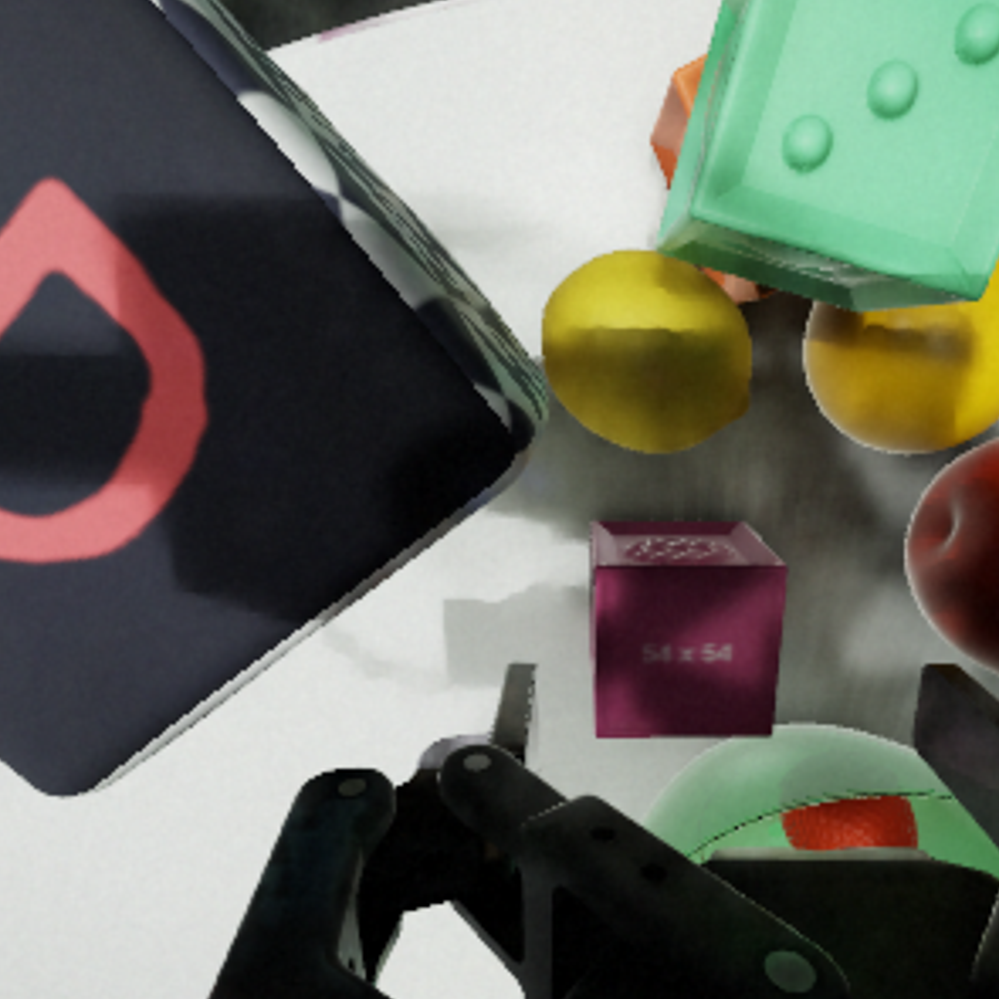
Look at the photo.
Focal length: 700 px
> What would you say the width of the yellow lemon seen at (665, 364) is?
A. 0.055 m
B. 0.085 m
A
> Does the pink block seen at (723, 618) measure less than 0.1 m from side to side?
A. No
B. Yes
B
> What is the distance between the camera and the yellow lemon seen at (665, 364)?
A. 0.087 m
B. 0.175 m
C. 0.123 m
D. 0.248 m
B
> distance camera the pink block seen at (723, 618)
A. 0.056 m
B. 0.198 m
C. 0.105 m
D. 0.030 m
B
